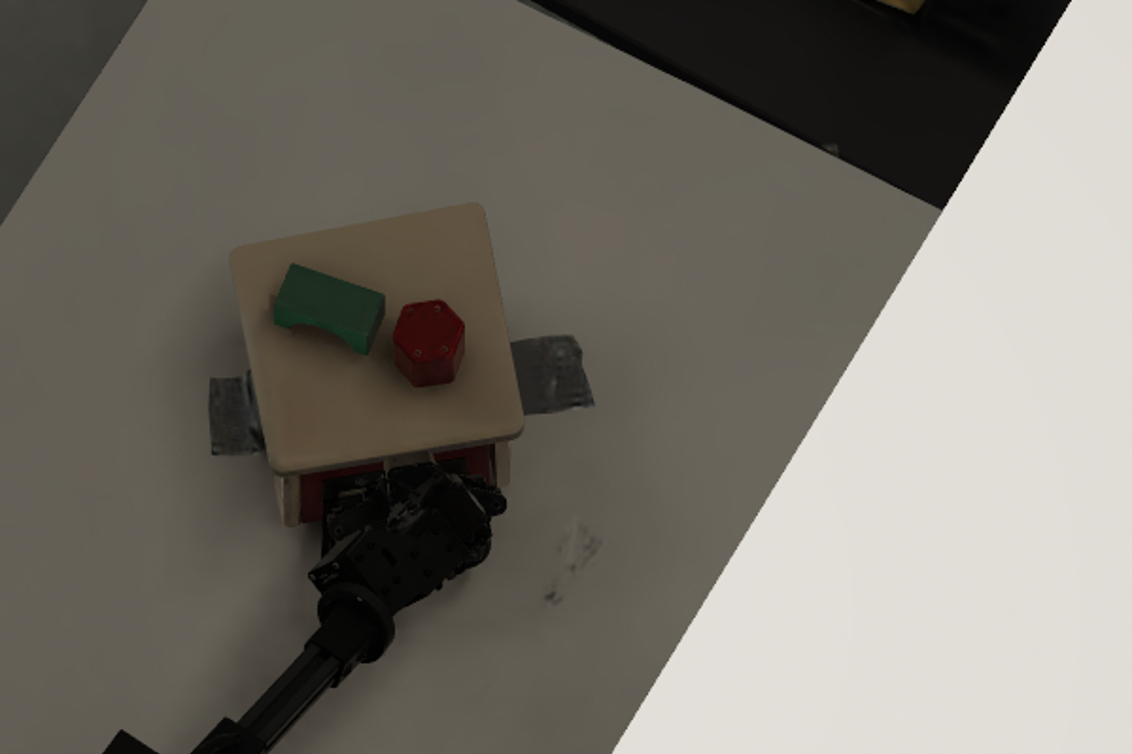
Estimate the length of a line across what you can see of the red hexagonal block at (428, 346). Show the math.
Real span ≈ 5.2 cm
Edge pixels: (428, 300), (428, 385)
Span in the image = 385 - 300 = 85 px
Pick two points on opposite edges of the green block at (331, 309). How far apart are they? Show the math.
Real span ≈ 6.2 cm
Edge pixels: (280, 292), (379, 326)
Span in the image = sqrt((379 - 280)^2 + (326 - 292)^2) = 105 px
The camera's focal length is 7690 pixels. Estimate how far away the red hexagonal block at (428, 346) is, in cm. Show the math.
Distance from the camera = focal length * real span / span in the image = 7690 * 5.2 / 85 = 470.4 cm
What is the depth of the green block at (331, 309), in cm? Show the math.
Distance from the camera = focal length * real span / span in the image = 7690 * 6.2 / 105 = 454.1 cm
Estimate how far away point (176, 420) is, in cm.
461.3
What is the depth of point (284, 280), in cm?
449.8
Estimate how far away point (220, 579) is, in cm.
457.9
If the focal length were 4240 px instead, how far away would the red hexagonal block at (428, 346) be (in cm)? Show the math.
Distance from the camera = focal length * real span / span in the image = 4240 * 5.2 / 85 = 259.4 cm
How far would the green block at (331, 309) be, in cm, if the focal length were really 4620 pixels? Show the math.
Distance from the camera = focal length * real span / span in the image = 4620 * 6.2 / 105 = 272.8 cm
